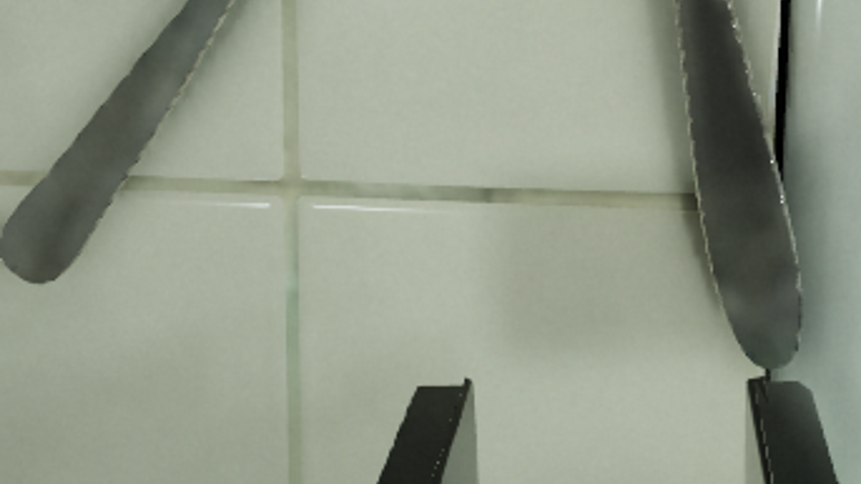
Query: Need the left-right offset of the metallic utensil near [771, 334] wrt the fingertips.
Result: right by 0.025 metres
Query: camera image wise should i go up or down to be aiming at the surface at [38, 6]
Result: up
Query: Do we move right or left to line up with the surface at [38, 6]?
Result: left
Query: Guess how far the metallic utensil near [771, 334] is from the lens.
Result: approx. 0.257 metres
